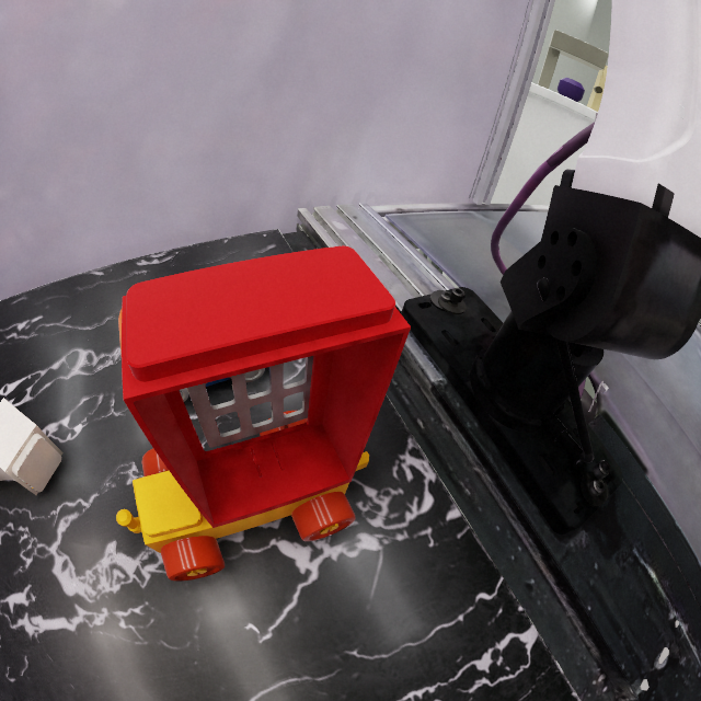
Between pixel 0,484 and pixel 317,207, the one that comes first in depth is pixel 0,484.
The distance between the camera and pixel 234,696 comes out to 9.8 cm.
From the look of it, pixel 677,313 is 10.8 cm from the camera.
From the viewpoint of this photo, pixel 280,692 is 10.3 cm away.
